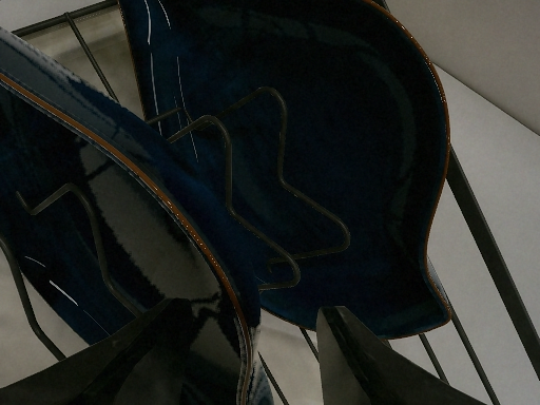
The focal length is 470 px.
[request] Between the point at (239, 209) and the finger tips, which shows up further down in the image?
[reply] The finger tips are further down in the image.
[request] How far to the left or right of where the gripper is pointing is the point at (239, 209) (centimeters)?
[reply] Best guess: 1.4 cm to the left.
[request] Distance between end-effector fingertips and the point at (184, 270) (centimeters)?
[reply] Roughly 4.6 cm.
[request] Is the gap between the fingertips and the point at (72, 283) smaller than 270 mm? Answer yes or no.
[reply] yes
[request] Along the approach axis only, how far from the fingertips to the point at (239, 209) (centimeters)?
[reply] Around 10.6 cm forward.
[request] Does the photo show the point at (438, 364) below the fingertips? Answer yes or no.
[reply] Yes.
